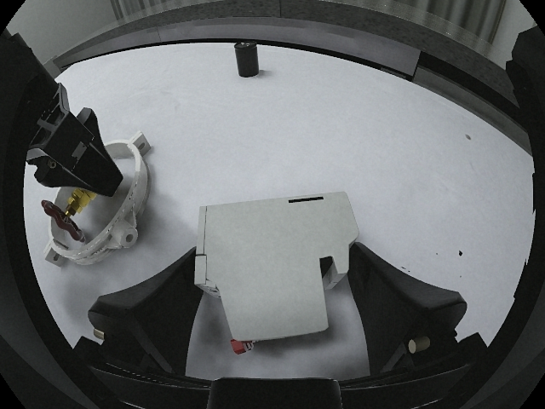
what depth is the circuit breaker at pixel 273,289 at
3in

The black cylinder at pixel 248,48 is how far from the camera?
8in

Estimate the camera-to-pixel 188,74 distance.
11in

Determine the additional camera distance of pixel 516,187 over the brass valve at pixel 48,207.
2in

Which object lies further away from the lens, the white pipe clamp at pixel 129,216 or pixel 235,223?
the white pipe clamp at pixel 129,216

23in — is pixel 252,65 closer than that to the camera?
yes

